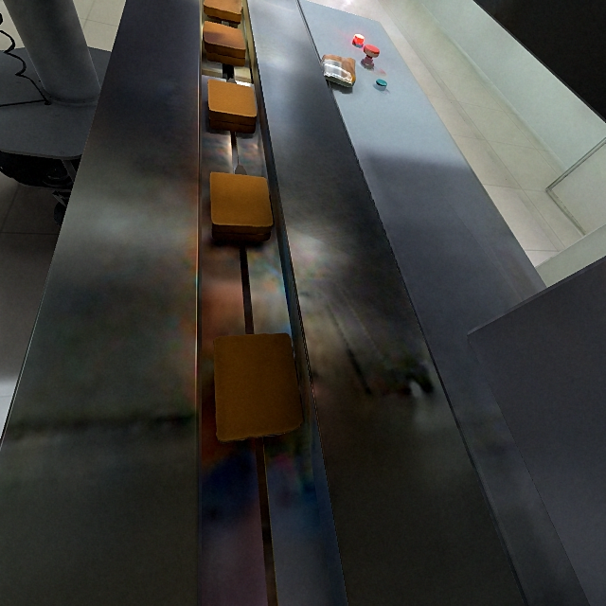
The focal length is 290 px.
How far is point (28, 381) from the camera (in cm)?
19.3
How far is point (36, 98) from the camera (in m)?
0.903
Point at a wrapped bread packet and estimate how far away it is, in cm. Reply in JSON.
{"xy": [340, 68], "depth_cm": 57.4}
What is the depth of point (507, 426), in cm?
30.5
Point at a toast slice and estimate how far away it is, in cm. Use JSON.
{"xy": [267, 383], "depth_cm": 24.1}
